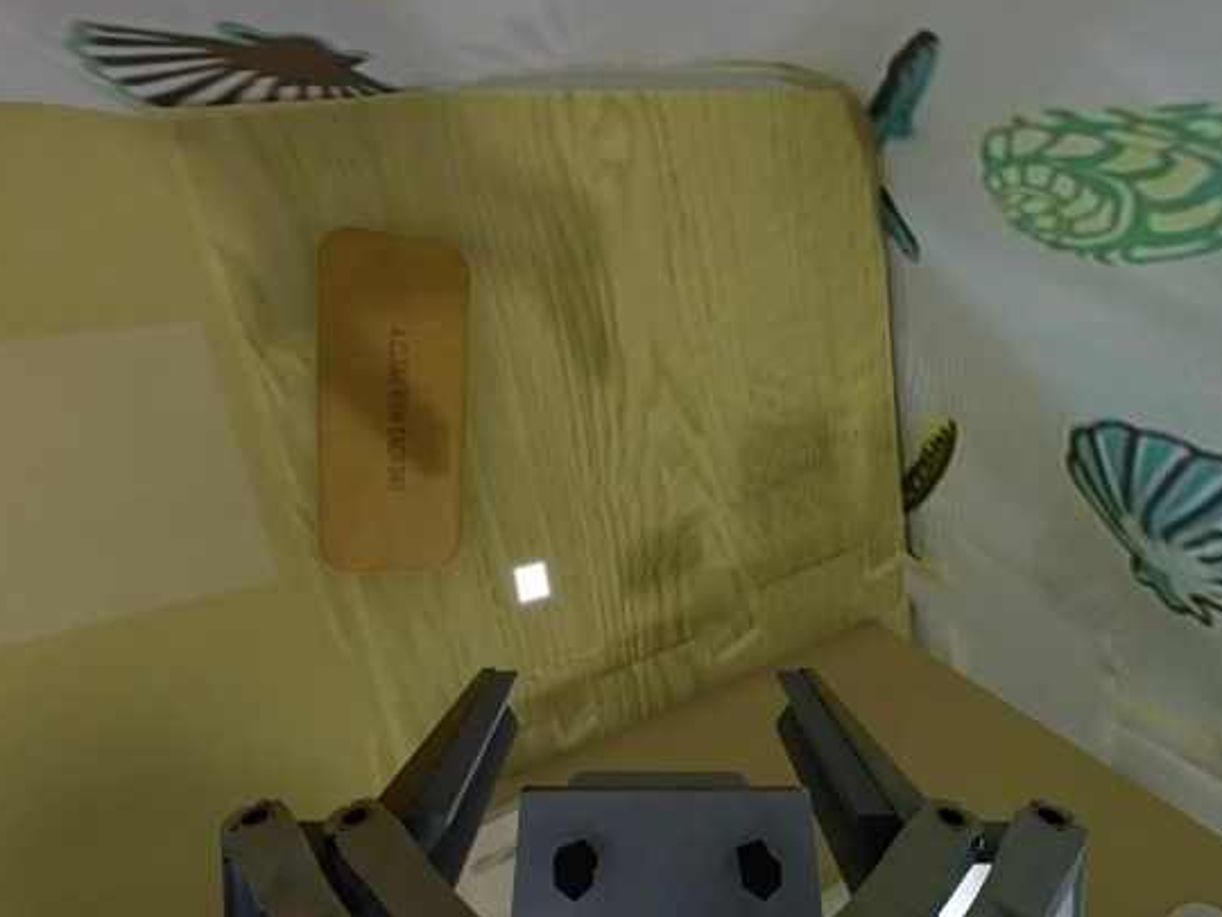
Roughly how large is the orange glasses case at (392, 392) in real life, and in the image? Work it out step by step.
Real span ≈ 16.1 cm
Edge pixels: (392, 230), (392, 572)
Apparent span = 572 - 230 = 342 px
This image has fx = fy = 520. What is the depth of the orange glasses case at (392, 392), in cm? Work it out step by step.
Depth = focal length · real span / apparent span = 520 · 16.1 / 342 = 24.5 cm
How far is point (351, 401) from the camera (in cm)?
23.8
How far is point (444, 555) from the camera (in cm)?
26.3
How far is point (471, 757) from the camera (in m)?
0.122
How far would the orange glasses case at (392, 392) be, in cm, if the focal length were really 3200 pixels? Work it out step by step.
Depth = focal length · real span / apparent span = 3200 · 16.1 / 342 = 150.6 cm
